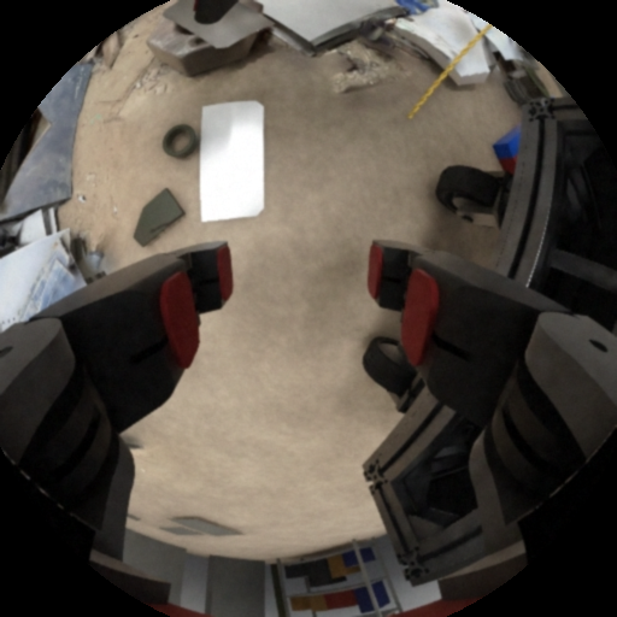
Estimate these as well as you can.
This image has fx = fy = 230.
Operator: Could you estimate how far the chunky beige-brown block at pixel (234, 56) is from the camera?
Robot: 19.6 cm
Operator: Could you estimate how far the thin flat plate at pixel (234, 171) is from the camera?
Robot: 29.3 cm
Operator: Could you estimate how far the surface at (253, 427) is from the camera?
Robot: 49.5 cm
Operator: Could you estimate how far the olive-green five-sided block at pixel (166, 206) is from the camera?
Robot: 28.4 cm
Operator: Could you estimate how far the surface at (341, 224) is from the camera?
Robot: 35.7 cm
Operator: Could you estimate how far the surface at (295, 219) is from the camera?
Robot: 34.2 cm
Operator: What's the camera depth reading for the surface at (503, 330)?
Robot: 4.6 cm
Operator: camera to the surface at (304, 352) distance pls
Robot: 43.6 cm
